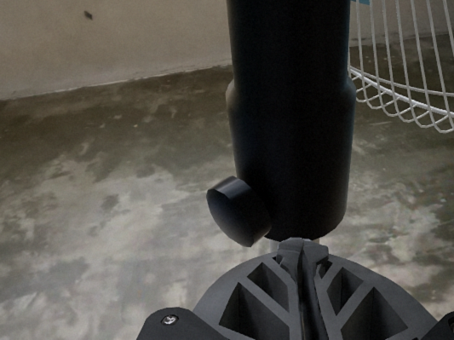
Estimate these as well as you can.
distance gripper fingertips→the fan stand at pixel (x=274, y=143)? Tell me briefly.

47 millimetres.

What do the fingertips have to move, sideways, up/down and forward/back, to reach the surface at (x=267, y=114)? Answer in a sentence.

The move is 7 millimetres left, 40 millimetres up and 35 millimetres forward.

In this wrist-cam shot, is the surface at (x=318, y=174) on the left or the right side of the fingers? Tell me briefly.

From what I can see, right.

I need the distance between the fingertips and the surface at (x=272, y=112). Answer in a sentence.

The fingertips are 55 millimetres from the surface at (x=272, y=112).

